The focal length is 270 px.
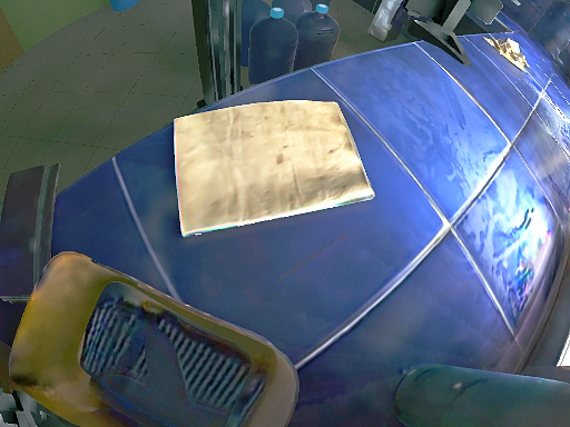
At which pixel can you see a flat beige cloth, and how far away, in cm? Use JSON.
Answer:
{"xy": [269, 164], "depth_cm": 28.1}

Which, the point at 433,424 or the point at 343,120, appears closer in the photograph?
the point at 433,424

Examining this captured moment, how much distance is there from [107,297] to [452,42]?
0.445 m

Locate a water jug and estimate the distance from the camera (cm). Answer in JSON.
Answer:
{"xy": [273, 53], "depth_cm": 104.7}

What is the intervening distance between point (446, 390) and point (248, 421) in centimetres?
16.8

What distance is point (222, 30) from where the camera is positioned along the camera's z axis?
1.860 feet

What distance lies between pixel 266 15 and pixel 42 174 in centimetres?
128.1

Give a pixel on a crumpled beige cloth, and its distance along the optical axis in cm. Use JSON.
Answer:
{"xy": [507, 50], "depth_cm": 55.9}

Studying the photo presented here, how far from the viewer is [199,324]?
21.7cm

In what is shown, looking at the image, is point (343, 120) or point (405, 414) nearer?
point (405, 414)

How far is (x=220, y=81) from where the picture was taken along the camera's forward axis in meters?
0.715

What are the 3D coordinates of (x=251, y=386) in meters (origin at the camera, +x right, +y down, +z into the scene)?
(-0.030, 0.154, 0.202)

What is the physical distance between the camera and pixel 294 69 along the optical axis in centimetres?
132.3

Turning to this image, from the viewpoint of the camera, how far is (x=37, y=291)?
125mm

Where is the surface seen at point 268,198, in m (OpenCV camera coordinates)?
(-0.016, -0.015, 0.266)

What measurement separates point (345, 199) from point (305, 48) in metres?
1.209

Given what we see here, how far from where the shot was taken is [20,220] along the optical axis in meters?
0.204

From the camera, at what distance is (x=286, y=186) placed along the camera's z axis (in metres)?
0.273

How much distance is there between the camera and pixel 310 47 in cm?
114.8
